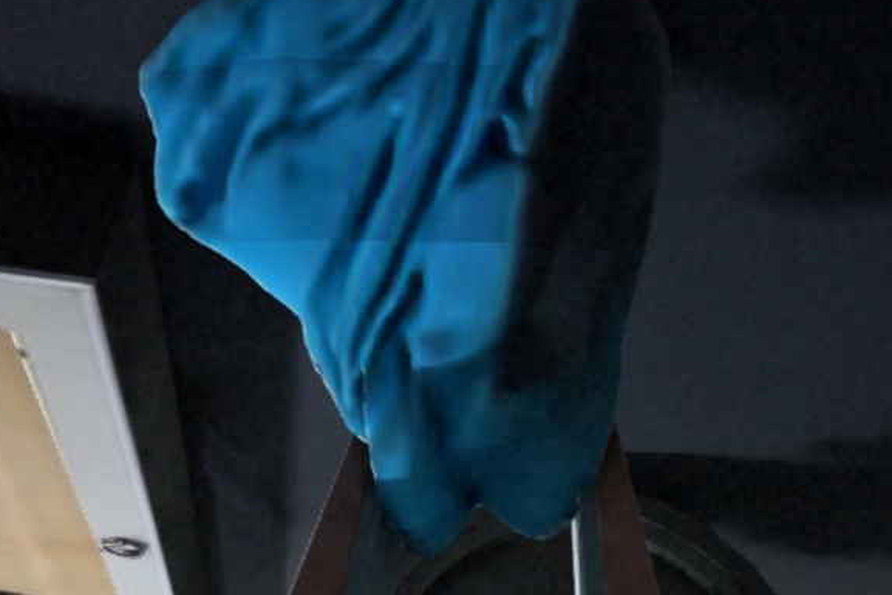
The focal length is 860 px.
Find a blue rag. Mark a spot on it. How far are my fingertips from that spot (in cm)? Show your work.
Where the fingertips would meet: at (489, 453), depth ~ 16.4 cm
Blue rag: at (495, 300), depth ~ 14.1 cm
Ahead = object depth - fingertip depth = 14.1 - 16.4 = -2.3 cm
Right of the fingertips ~ 0.2 cm
Down from the fingertips ~ -2.7 cm
Total distance = sqrt(ahead**2 + right**2 + down**2) = sqrt((-2.3)**2 + 0.2**2 + (-2.7)**2) = 3.6 cm
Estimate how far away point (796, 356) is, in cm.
27.4
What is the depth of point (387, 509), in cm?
13.8
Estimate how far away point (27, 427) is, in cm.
23.6
